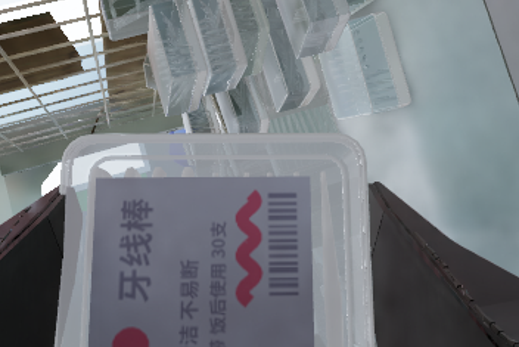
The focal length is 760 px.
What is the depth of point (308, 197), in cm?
13.9
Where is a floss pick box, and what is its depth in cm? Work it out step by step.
Pixel: (232, 58)
Edges: (200, 42), (240, 35)
Size in pixels = sqrt((240 - 200)^2 + (42 - 35)^2) = 41 px
Actual size ≈ 2.6 cm
Distance from the camera = focal length * actual size / size in pixels = 760 * 2.6 / 41 = 48.2 cm
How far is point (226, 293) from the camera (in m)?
0.134
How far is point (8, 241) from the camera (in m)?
0.110
